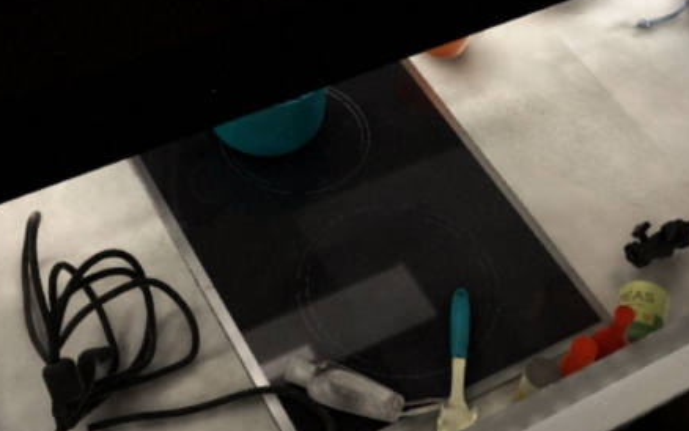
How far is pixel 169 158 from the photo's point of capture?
1086 millimetres

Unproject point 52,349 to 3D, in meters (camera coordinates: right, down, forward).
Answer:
(-0.219, 0.101, 0.893)

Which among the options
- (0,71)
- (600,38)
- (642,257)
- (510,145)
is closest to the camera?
(0,71)

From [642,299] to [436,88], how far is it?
12.33 inches

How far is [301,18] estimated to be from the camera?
1.284 ft

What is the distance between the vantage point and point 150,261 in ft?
3.355

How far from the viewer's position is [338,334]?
98.6 centimetres

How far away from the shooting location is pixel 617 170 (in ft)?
3.673

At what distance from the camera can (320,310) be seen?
999 millimetres

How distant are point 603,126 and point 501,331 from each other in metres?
0.270

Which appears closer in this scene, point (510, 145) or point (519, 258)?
point (519, 258)

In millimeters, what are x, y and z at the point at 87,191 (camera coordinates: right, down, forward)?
(-231, -22, 1063)

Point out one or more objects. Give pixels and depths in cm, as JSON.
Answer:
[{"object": "coiled black cable", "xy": [70, 387], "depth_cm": 89.0}, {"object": "small translucent bottle", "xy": [337, 395], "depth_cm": 92.9}, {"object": "pasta server", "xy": [460, 338], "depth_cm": 97.7}]

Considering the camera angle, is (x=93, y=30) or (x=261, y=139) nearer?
(x=93, y=30)

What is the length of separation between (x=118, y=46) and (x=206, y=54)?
2.9 centimetres

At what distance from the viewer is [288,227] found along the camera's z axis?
1.048 metres

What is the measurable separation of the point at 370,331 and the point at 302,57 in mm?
603

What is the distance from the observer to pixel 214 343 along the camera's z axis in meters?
0.979
